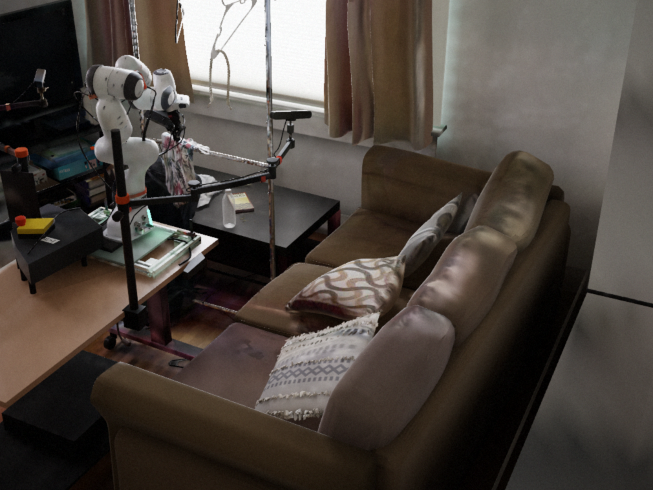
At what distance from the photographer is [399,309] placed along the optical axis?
154.33 inches

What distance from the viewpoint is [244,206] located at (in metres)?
4.723

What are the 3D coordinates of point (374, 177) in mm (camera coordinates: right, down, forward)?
(239, -335, 4670)

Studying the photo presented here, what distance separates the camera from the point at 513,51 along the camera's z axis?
4.517 m

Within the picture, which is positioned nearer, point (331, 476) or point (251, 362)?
point (331, 476)

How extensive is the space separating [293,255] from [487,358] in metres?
1.552

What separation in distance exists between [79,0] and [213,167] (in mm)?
1238

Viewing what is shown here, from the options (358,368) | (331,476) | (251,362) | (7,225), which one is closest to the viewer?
(331,476)

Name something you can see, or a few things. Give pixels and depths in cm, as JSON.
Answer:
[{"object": "white coat hanger", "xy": [213, 50], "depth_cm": 396.7}, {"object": "water bottle", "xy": [228, 207], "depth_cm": 449.9}, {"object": "striped pillow", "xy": [428, 233], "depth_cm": 398.4}, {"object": "clothes rack", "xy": [269, 78], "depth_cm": 400.9}, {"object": "patterned pillow", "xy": [347, 300], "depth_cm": 363.2}]

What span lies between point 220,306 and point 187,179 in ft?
2.827

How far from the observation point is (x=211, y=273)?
5.071 meters

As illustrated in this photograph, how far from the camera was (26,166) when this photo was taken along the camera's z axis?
144.38 inches

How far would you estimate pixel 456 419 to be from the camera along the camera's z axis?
3.306 metres

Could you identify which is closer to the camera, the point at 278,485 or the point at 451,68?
the point at 278,485

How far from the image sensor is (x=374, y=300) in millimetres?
3593

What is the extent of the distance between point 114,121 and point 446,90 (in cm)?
190.2

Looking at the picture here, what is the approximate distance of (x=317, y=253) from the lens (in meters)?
4.338

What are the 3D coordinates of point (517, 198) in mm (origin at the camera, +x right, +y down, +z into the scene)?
(809, -196, 3981)
